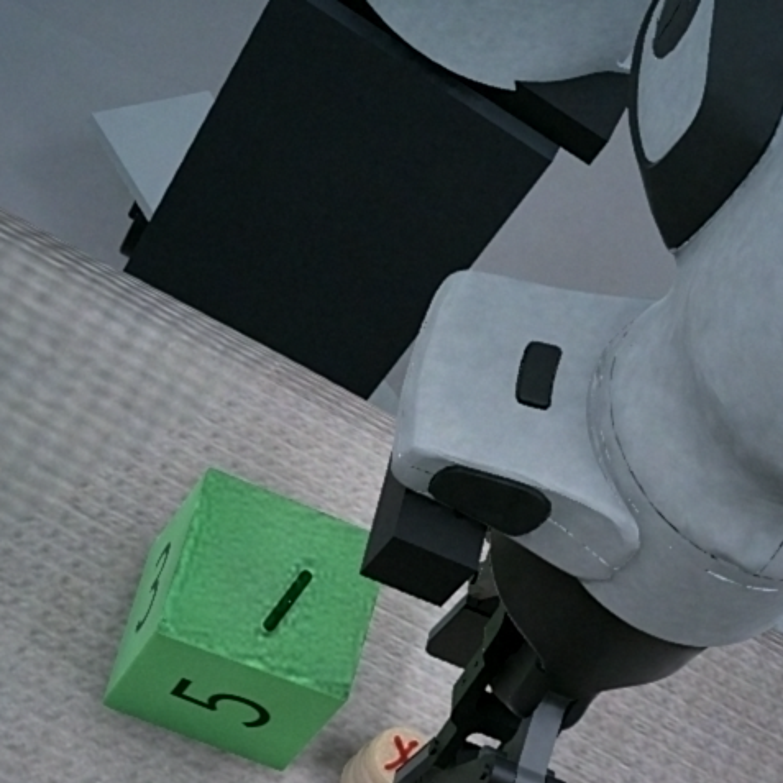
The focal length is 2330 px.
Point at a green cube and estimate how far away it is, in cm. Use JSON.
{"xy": [276, 596], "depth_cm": 78.9}
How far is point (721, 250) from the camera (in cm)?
56.8
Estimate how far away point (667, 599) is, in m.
0.622
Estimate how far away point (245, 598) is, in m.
0.784
